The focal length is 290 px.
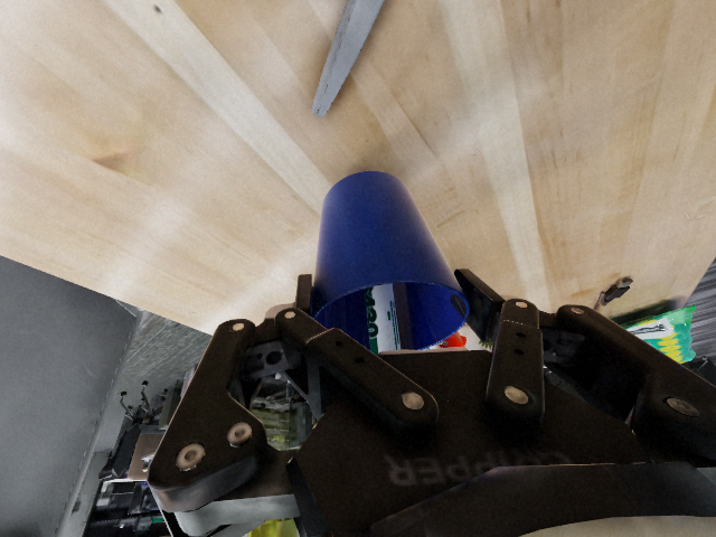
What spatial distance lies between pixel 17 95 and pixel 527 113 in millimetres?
308

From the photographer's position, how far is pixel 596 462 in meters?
0.066

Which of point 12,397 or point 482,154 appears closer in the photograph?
point 482,154

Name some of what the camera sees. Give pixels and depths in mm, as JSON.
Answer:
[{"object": "black scissors", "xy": [339, 56], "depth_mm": 153}]

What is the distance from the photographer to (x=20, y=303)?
0.975 metres

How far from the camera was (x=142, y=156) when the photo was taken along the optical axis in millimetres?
186

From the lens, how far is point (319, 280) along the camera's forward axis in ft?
0.474

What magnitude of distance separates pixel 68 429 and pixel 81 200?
1540 mm

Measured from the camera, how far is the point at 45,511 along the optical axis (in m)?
1.003

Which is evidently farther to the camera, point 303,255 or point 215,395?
point 303,255

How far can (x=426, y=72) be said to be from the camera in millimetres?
173

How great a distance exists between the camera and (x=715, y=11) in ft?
0.565

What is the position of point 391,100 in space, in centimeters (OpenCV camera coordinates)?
(1.9, -10.4, 18.2)

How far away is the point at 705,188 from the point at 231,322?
0.404 meters

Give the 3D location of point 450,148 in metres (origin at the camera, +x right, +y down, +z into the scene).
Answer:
(0.064, -0.086, 0.215)

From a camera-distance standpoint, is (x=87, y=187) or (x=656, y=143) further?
(x=656, y=143)

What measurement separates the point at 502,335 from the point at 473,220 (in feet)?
0.664

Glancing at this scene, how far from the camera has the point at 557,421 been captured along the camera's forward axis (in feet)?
0.247
